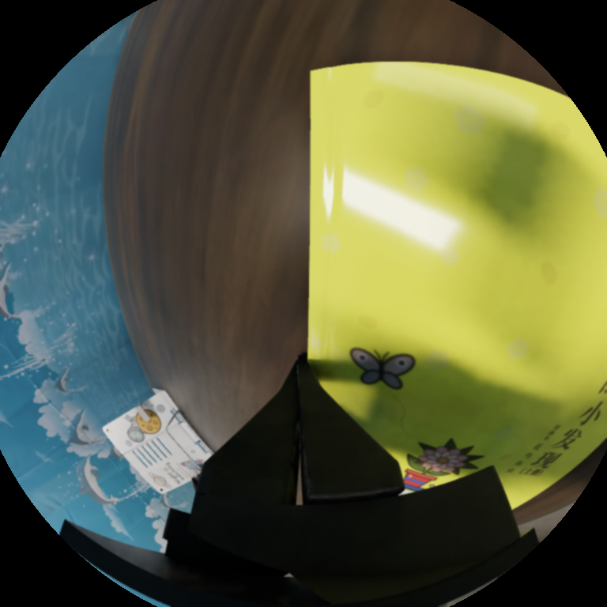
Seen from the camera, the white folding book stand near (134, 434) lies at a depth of 34.2 cm.
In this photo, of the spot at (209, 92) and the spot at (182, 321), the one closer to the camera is the spot at (209, 92).
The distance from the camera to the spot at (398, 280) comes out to 6.4 cm.
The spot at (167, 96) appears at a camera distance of 8.8 cm.
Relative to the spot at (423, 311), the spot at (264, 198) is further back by 2.2 cm.
